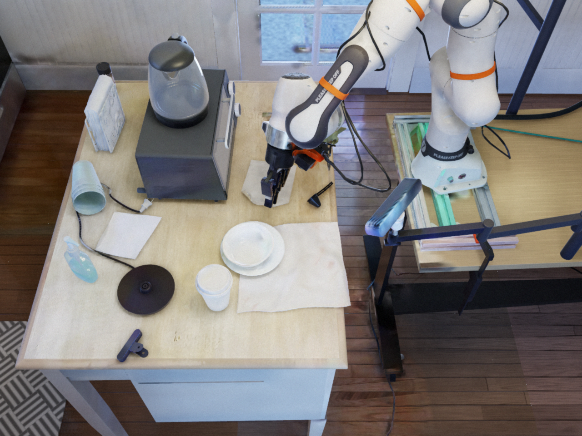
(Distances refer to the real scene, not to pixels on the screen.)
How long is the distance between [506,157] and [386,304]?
80.2cm

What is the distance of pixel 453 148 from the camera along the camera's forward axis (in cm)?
160.3

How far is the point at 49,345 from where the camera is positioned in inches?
55.89

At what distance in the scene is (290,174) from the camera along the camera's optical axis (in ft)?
5.73

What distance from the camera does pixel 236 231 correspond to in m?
1.58

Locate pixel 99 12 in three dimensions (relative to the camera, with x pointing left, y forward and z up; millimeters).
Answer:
(954, 2895, 1027)

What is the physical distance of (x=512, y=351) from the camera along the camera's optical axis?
2395mm

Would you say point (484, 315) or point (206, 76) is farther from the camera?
point (484, 315)

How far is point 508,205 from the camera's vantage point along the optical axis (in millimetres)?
1747

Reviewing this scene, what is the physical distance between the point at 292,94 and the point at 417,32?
1876mm

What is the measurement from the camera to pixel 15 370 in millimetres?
2304

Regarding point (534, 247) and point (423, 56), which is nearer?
point (534, 247)

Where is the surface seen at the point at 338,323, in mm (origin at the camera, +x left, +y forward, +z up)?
(-120, 1465, -266)

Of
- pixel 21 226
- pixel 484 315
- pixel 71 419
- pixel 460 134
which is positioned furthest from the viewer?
pixel 21 226

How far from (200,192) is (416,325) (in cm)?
125.3

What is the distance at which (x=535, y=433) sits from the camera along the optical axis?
2201mm

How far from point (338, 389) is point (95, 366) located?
115.5 cm

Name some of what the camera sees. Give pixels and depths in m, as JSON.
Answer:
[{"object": "glass electric kettle", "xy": [178, 99], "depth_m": 1.487}, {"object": "white bowl", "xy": [250, 250], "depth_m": 1.579}, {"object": "hand sanitizer bottle", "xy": [90, 275], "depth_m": 1.489}, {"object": "white napkin", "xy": [136, 231], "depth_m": 1.614}, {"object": "toaster oven", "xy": [178, 155], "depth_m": 1.517}]
